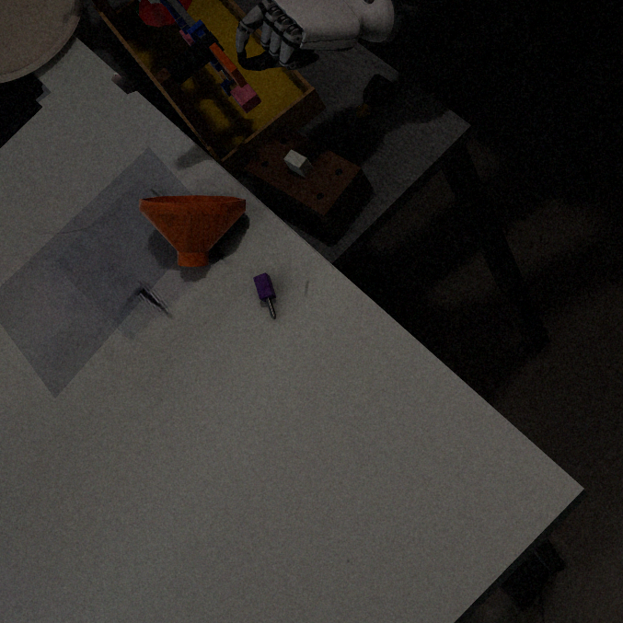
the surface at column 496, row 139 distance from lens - 2.28 meters
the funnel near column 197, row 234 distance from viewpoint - 1.41 meters
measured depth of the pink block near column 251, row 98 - 1.48 meters
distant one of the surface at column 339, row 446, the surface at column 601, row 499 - the surface at column 601, row 499
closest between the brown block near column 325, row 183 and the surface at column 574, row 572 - the brown block near column 325, row 183
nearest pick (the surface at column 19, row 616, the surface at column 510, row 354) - the surface at column 19, row 616
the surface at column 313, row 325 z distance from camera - 1.38 meters
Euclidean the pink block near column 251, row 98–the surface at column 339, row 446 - 0.44 meters
